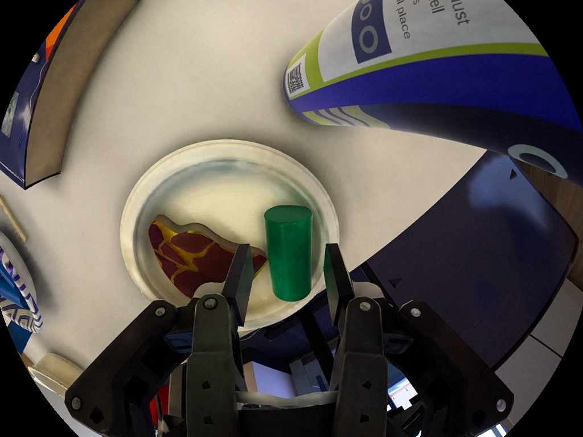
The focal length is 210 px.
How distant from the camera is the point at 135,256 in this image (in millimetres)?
109

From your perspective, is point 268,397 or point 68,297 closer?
point 268,397

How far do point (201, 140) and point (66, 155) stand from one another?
0.107m

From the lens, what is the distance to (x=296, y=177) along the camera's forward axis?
11.7 cm

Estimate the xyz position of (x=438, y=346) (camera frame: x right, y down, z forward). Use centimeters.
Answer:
(4.5, 4.0, 4.5)

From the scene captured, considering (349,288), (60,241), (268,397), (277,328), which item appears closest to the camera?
(268,397)

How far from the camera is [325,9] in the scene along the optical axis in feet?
0.288

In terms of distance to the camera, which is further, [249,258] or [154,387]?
[249,258]

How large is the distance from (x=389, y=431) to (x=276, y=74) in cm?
16.0

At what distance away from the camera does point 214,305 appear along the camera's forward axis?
0.210ft

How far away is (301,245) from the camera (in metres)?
0.119

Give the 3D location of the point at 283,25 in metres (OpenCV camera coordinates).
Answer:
(-0.005, -0.117, 0.089)

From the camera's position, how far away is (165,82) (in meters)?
0.087

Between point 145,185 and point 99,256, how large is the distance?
8.8 cm

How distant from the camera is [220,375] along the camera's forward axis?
0.128ft

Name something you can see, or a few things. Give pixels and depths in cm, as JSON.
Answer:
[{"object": "green cylinder", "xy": [296, 231], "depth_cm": 11.4}]

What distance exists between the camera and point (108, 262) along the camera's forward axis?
0.390ft

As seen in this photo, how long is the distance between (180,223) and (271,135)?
8.0cm
